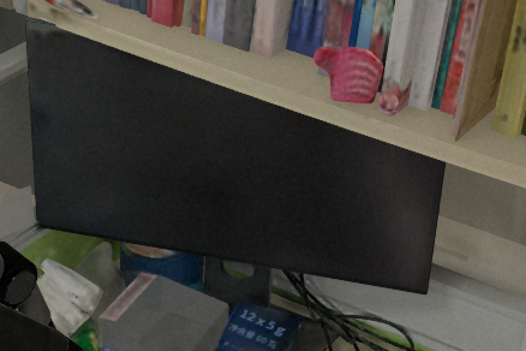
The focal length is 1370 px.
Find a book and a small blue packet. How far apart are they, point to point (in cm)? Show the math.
Book: pixel (263, 37), depth ≈ 166.3 cm
Small blue packet: pixel (268, 345), depth ≈ 192.3 cm
Offset in the image plane ≈ 40.3 cm
Depth offset = 192.3 - 166.3 = 26.0 cm
Distance = sqrt(offset in the image plane^2 + depth offset^2) = sqrt(40.3^2 + 26.0^2) = 48.0 cm
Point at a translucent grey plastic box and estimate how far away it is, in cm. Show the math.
Position in the image: (149, 310)
Edge pixels: (111, 304), (216, 347)
Size in pixels = sqrt((216 - 111)^2 + (347 - 304)^2) = 113 px
Real size ≈ 16.1 cm
Depth = focal length * real size / size in pixels = 1370 * 16.1 / 113 = 195.2 cm
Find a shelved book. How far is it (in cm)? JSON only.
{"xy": [240, 22], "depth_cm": 166.9}
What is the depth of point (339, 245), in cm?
184.5
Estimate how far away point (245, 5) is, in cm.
165.4
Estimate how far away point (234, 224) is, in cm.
187.0
